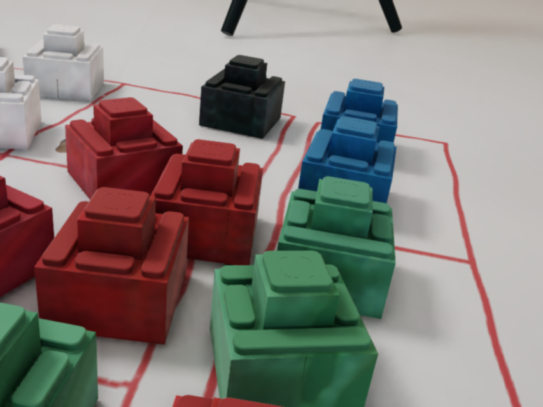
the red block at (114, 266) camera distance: 14.1 cm
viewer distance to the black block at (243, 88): 27.1 cm
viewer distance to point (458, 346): 16.4 cm
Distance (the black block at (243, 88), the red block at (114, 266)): 14.8 cm
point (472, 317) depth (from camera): 17.6 cm
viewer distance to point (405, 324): 16.9 cm
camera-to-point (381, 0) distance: 50.6 cm
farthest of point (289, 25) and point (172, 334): Point (289, 25)
